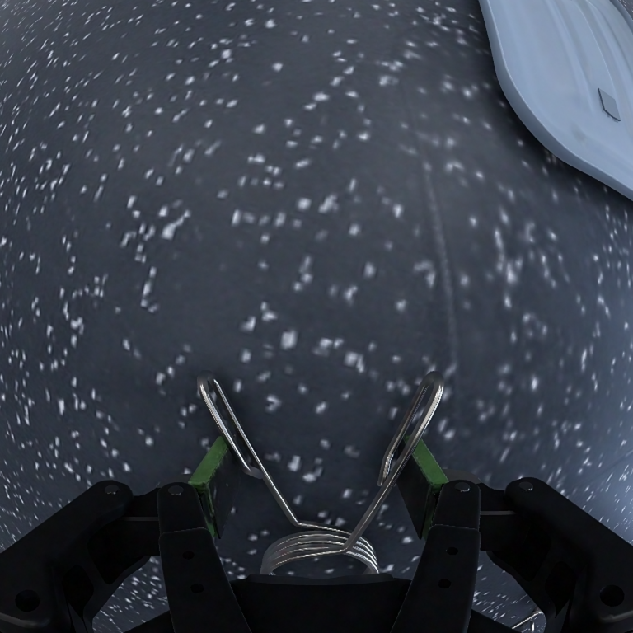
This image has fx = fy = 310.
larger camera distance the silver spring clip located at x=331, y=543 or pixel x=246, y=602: The silver spring clip located at x=331, y=543.
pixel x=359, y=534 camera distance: 102 mm.
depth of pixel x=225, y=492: 93 mm.
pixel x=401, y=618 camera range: 31 mm.
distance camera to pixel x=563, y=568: 42 mm.
